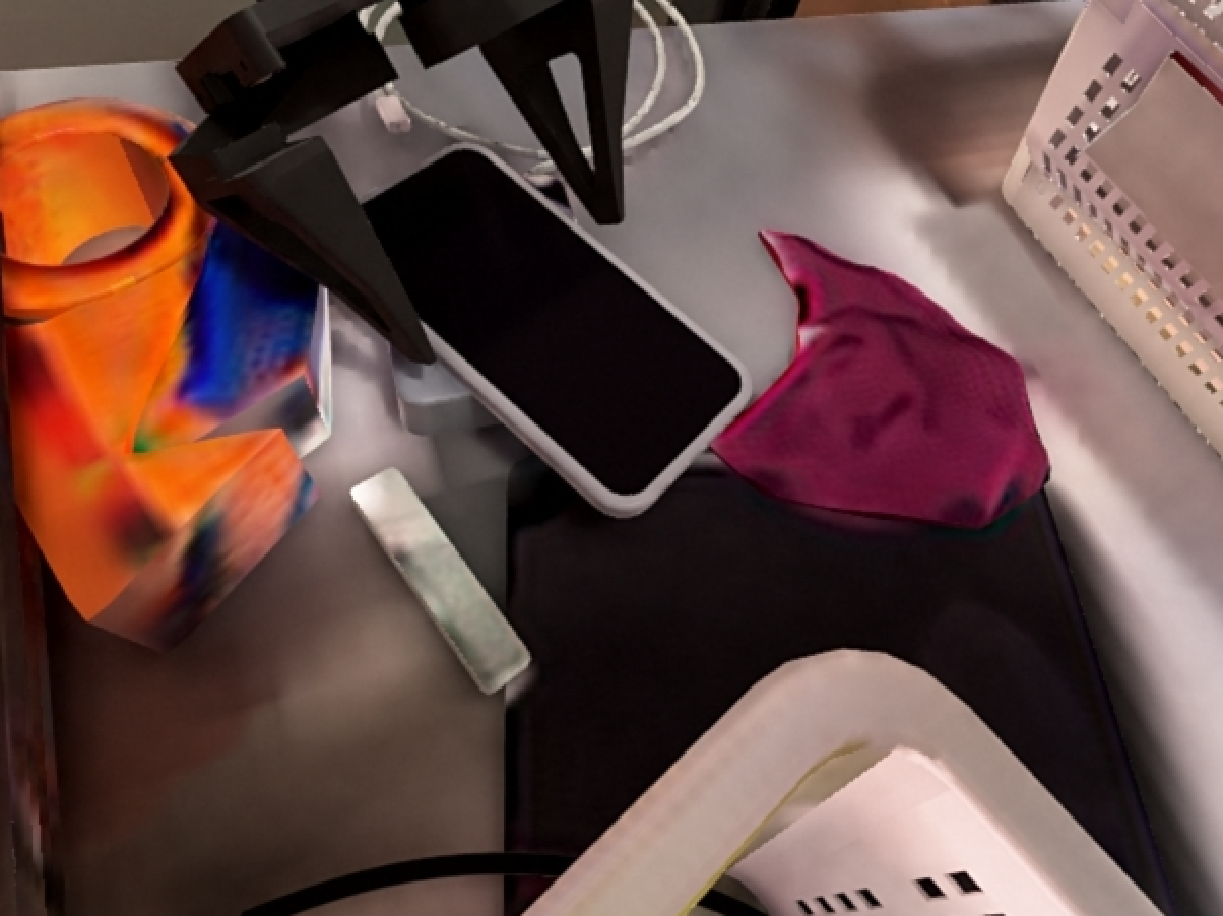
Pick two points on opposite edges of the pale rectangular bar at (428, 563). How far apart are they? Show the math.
Real size: about 8.2 cm
Endpoints: (368, 479), (510, 678)
Apparent size = sqrt((510 - 368)^2 + (678 - 479)^2) = 244 px
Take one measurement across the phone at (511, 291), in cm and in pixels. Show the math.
Real size: about 15.2 cm
Endpoints: (391, 181), (694, 458)
Apparent size = sqrt((694 - 391)^2 + (458 - 181)^2) = 411 px
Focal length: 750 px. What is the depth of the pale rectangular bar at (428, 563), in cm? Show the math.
Depth = focal length * real size / apparent size = 750 * 8.2 / 244 = 25.2 cm
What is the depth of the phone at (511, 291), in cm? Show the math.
Depth = focal length * real size / apparent size = 750 * 15.2 / 411 = 27.7 cm
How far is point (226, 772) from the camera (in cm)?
21.8
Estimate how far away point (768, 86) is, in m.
0.404
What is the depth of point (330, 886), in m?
0.207
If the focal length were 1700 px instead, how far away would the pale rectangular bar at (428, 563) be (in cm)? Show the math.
Depth = focal length * real size / apparent size = 1700 * 8.2 / 244 = 57.1 cm
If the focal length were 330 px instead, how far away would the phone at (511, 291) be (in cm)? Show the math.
Depth = focal length * real size / apparent size = 330 * 15.2 / 411 = 12.2 cm
